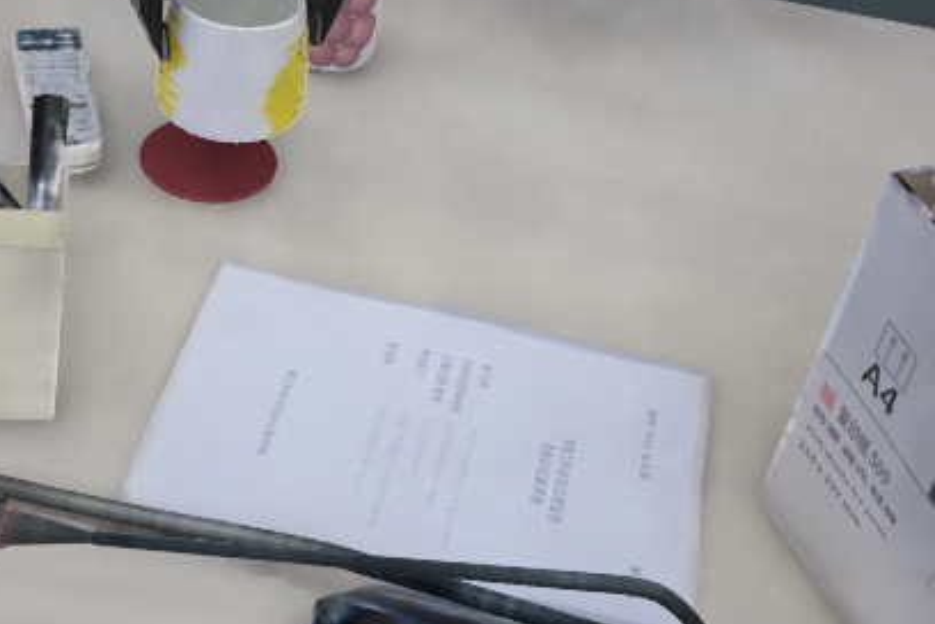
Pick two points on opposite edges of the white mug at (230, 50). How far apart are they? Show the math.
Real size ≈ 8.6 cm
Endpoints: (169, 50), (309, 50)
Apparent size = 309 - 169 = 140 px
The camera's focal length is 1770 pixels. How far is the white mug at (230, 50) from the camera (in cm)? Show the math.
Distance = focal length * real size / apparent size = 1770 * 8.6 / 140 = 108.7 cm
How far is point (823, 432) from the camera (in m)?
0.93
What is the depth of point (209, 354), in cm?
101.9
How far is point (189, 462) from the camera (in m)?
0.95
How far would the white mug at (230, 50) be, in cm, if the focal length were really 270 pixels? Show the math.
Distance = focal length * real size / apparent size = 270 * 8.6 / 140 = 16.6 cm
